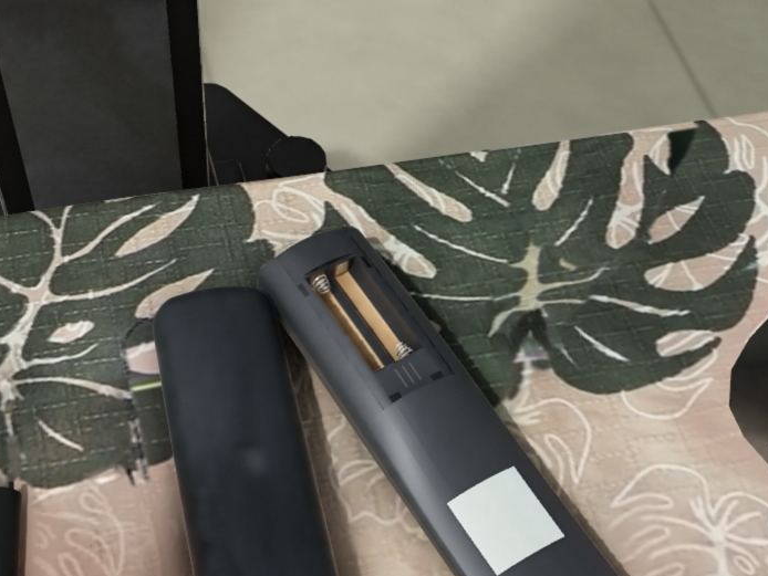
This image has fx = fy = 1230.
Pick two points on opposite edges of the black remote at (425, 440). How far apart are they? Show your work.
True size ~ 4.7 cm
Opposite edges: (381, 471), (486, 398)
Size in the image = sqrt((486 - 381)**2 + (471 - 398)**2) = 128 px
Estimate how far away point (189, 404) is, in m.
0.431
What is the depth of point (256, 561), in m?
0.399
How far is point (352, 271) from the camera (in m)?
0.474
